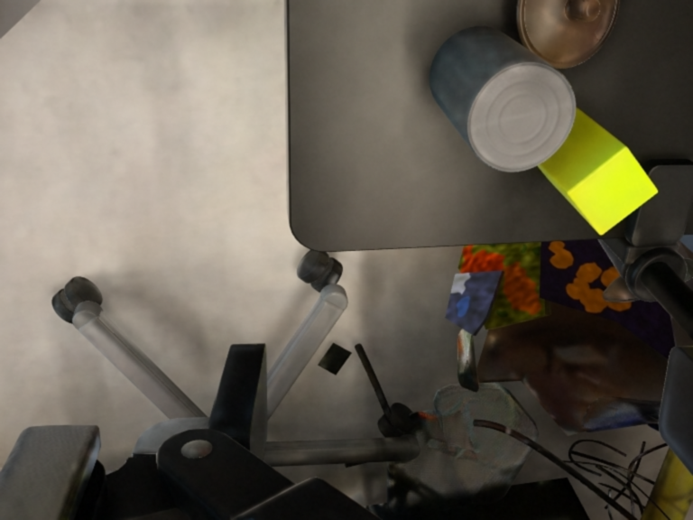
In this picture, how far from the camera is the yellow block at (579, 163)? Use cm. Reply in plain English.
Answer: The estimated depth of the yellow block at (579, 163) from the camera is 30.9 cm.
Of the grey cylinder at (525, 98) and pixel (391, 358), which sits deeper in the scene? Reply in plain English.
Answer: Depth comparison of the grey cylinder at (525, 98) and pixel (391, 358): the farther is pixel (391, 358).
